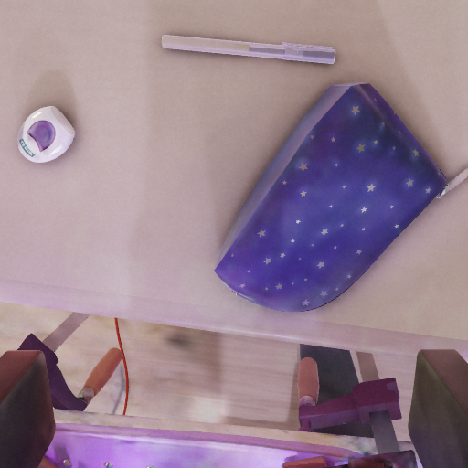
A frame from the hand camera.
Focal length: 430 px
how far do I still have to push forward to be even with the thin pen @ (x=227, y=46) Approx. 11.4 inches.
how far do I still have to push forward to be even with the dark blue starry pouch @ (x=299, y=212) Approx. 9.1 inches.
how far do I still have to push forward to be even with the white egg-shaped container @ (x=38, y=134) Approx. 11.5 inches.
how far do I still have to push forward to be even with point (x=287, y=105) Approx. 11.4 inches.
how far do I still have to push forward to be even with point (x=429, y=32) Approx. 11.1 inches.
how far do I still have to push forward to be even with point (x=460, y=249) Approx. 10.3 inches.
If the gripper were to line up with the dark blue starry pouch, would it shift left or right? Right.
